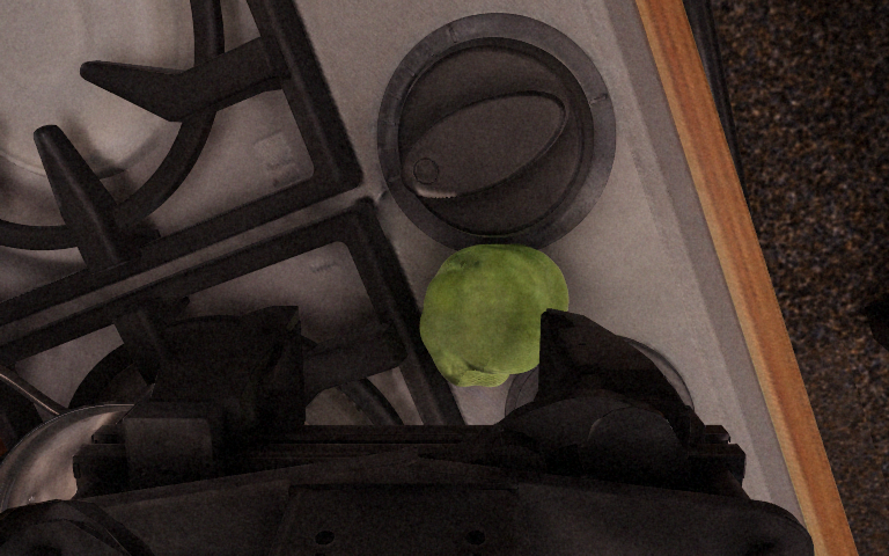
Operator: Does the green vegetable at pixel x=479, y=294 lie left or right of the jaws?
Robot: Right.
Operator: I need to line up with the stove knob at pixel x=472, y=160. How far sideways? No need to be exact. Say it as you would aloud.
Robot: Right by one centimetre.
Operator: Give the distance from the end effector fingertips to the spot at pixel x=425, y=256. No need to be exact. Say it as you would aloud.
Robot: Five centimetres.
Operator: I need to point straight at the spot at pixel x=43, y=240. How much left/right, how much up/down? No need to be exact. Say it as you would aloud.
Robot: Left by ten centimetres, then up by two centimetres.
Operator: Estimate how much forward motion is left before the fingertips draw level with the stove knob at pixel x=472, y=160. No need to be exact. Say it as you would aloud.
Robot: Two centimetres.
Operator: Need the left-right offset of the spot at pixel x=120, y=20 wrt the fingertips. No need to be exact. Say it as you would aloud.
Robot: Left by eight centimetres.
